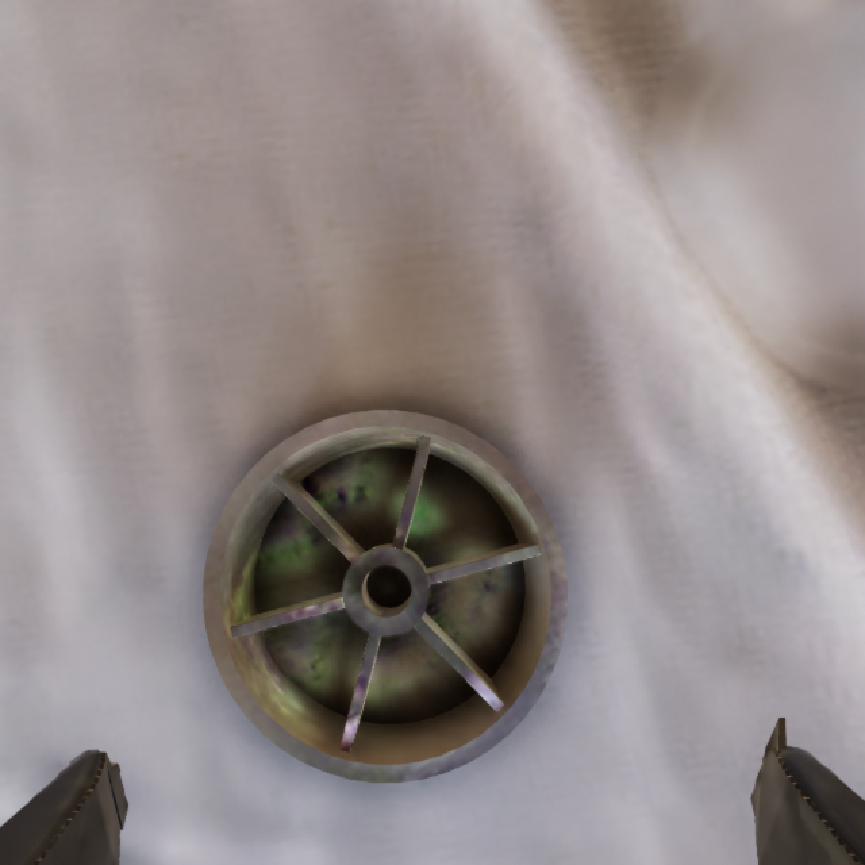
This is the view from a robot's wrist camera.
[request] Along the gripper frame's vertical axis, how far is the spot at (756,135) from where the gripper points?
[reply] up: 6.3 centimeters
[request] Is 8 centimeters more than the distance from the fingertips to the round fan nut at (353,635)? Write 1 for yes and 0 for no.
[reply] 1
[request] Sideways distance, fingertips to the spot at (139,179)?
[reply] left: 5.3 centimeters
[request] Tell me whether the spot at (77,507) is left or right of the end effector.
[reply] left
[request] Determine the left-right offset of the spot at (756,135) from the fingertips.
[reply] right: 5.5 centimeters
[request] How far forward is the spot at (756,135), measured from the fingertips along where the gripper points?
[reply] 8.5 centimeters
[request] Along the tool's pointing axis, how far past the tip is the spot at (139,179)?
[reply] 7.7 centimeters
